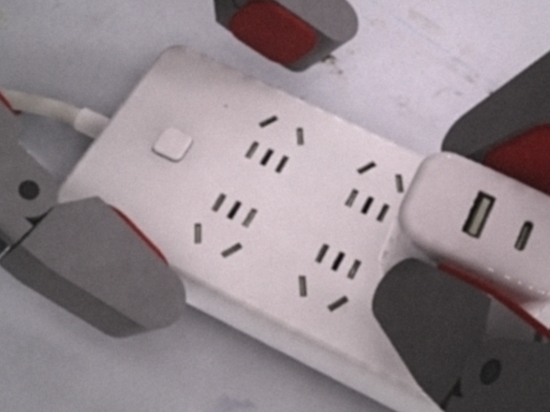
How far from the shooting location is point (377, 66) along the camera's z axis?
0.37 metres

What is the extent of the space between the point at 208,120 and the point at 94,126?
0.05 metres

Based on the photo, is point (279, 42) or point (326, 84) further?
point (326, 84)

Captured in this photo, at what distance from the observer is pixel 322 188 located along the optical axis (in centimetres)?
31.1

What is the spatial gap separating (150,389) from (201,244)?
0.181ft

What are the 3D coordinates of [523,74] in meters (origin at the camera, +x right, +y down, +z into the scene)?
(0.069, -0.037, 0.230)

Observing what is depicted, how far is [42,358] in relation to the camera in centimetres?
31.0

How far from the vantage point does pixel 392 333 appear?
0.21 m

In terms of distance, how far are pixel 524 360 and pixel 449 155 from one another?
0.07m

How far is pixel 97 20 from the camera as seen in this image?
1.236 ft

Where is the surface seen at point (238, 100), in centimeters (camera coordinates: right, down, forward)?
(-1.4, -4.1, 32.6)

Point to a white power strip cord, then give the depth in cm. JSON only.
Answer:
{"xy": [47, 103], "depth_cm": 33.6}

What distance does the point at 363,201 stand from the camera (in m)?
0.31

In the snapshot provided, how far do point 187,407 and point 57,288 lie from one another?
7.2cm

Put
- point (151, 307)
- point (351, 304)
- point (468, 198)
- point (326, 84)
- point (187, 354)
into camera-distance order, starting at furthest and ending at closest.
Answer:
point (326, 84) > point (187, 354) > point (351, 304) > point (151, 307) > point (468, 198)

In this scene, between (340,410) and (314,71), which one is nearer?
(340,410)

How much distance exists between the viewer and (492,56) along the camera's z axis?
0.38 meters

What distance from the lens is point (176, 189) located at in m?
0.31
